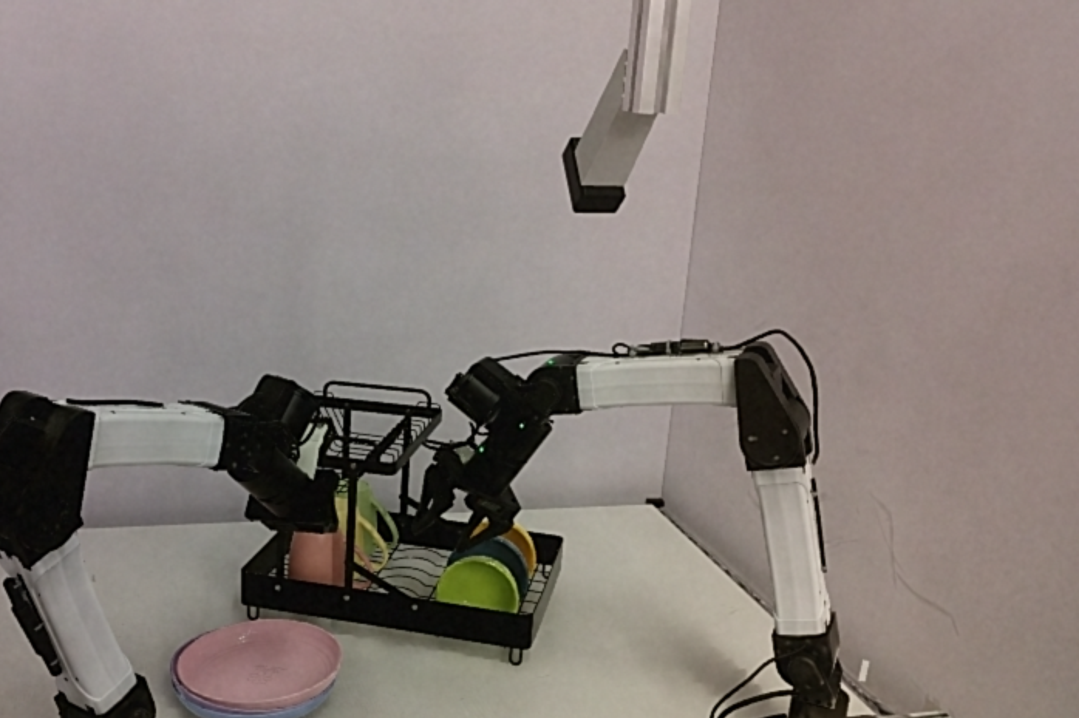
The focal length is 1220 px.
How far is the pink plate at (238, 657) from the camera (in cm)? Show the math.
Physical size ≈ 19.9 cm
Edge pixels: (176, 664), (341, 664)
Size in pixels = 341 - 176 = 165 px
Distance = focal length * physical size / size in pixels = 1220 * 19.9 / 165 = 147.1 cm
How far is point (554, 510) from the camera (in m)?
2.10
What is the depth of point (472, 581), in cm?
165.8
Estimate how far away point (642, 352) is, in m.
1.36
